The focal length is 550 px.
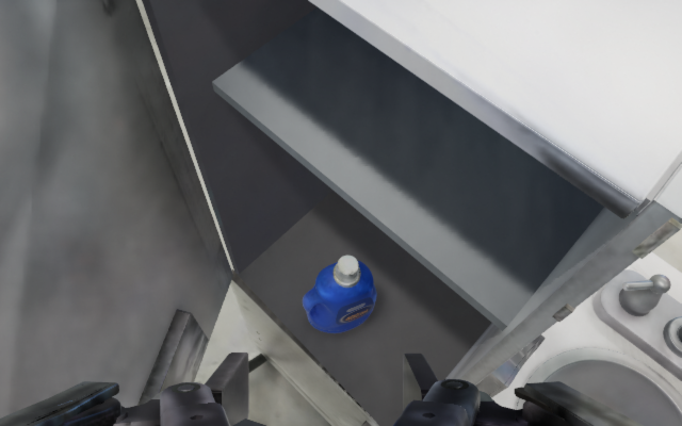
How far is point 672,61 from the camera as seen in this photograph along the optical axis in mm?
165

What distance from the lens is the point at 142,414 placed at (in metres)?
0.13

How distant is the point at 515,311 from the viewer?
0.30 m

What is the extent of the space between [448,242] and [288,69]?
15.9 cm

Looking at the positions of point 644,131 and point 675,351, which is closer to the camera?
point 644,131

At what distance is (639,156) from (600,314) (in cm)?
42.1

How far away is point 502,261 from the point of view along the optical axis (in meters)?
0.31

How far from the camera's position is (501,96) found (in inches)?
6.15

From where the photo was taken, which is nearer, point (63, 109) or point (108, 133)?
point (63, 109)

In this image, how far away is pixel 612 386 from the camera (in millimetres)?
524

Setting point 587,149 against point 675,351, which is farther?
point 675,351

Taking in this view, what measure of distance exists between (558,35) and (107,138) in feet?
0.73

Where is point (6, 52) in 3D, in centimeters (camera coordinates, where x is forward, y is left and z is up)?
(20.5, 12.3, 5.9)

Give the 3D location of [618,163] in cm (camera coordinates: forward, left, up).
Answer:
(14.7, -7.3, 1.3)

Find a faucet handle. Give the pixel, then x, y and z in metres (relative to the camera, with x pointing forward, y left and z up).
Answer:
(642,294), at (0.490, -0.266, -0.072)

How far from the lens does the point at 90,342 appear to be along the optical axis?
0.32 metres

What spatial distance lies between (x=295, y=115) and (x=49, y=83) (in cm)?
15.3

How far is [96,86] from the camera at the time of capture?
268mm

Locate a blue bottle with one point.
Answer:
(348,302)
